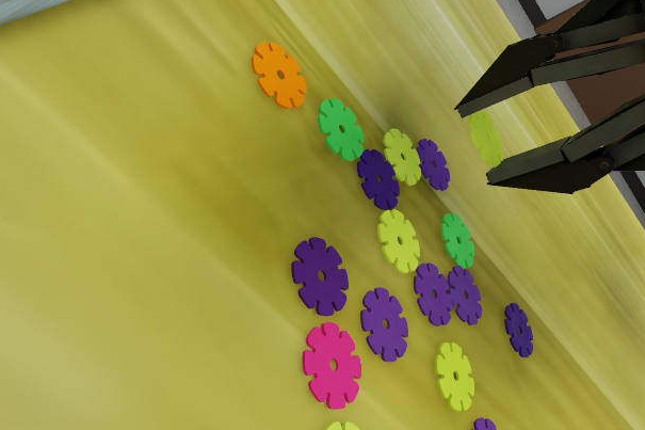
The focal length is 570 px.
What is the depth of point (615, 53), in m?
0.242
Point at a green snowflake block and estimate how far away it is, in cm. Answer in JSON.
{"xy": [328, 110], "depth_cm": 27.7}
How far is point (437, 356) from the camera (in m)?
0.275
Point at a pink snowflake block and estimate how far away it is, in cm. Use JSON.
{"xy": [323, 382], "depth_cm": 21.5}
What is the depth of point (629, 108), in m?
0.249
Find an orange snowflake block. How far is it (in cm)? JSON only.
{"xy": [274, 58], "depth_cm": 26.0}
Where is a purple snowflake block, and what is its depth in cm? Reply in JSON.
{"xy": [312, 260], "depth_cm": 23.4}
